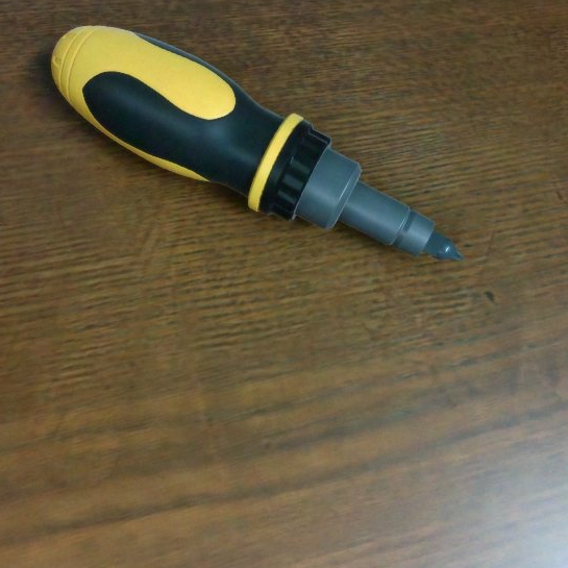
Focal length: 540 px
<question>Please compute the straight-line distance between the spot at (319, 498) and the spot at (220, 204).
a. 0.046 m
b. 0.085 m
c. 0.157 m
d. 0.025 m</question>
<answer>b</answer>
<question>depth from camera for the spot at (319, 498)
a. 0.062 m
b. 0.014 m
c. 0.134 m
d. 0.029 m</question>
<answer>c</answer>
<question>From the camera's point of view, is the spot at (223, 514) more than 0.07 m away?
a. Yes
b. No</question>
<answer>a</answer>
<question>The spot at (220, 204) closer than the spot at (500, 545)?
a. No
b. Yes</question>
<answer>a</answer>
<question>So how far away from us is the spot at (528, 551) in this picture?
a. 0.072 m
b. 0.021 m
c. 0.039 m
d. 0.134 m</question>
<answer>d</answer>
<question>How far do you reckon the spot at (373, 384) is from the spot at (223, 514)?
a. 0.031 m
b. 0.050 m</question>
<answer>b</answer>
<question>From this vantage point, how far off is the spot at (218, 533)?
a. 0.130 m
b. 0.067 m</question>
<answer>a</answer>
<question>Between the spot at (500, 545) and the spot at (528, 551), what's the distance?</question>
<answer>0.007 m</answer>
